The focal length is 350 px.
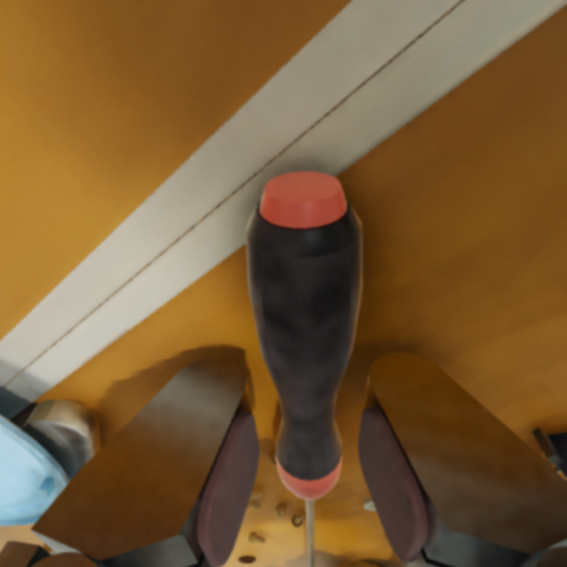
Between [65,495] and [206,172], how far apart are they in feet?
0.24

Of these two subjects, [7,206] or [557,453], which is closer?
[7,206]

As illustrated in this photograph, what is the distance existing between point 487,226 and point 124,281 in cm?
9.4

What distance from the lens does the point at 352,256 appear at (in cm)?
6.5

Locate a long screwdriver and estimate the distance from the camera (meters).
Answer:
(297, 239), 0.061 meters

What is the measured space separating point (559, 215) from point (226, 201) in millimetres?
79

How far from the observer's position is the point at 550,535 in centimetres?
5.8

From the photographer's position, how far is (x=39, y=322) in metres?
0.10

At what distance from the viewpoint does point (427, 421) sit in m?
0.08

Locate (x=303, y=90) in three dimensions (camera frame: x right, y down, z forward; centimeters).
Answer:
(0.4, -3.5, 6.7)

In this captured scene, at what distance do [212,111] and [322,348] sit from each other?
52mm

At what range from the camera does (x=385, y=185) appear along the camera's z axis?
0.259ft

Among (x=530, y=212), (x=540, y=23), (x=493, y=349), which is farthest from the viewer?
(x=493, y=349)

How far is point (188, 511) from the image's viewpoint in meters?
0.07

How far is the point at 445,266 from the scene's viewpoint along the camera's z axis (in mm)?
92

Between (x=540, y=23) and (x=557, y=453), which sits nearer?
(x=540, y=23)

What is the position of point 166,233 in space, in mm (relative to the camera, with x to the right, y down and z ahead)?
(-28, -12, 86)

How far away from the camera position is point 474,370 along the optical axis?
0.12 m
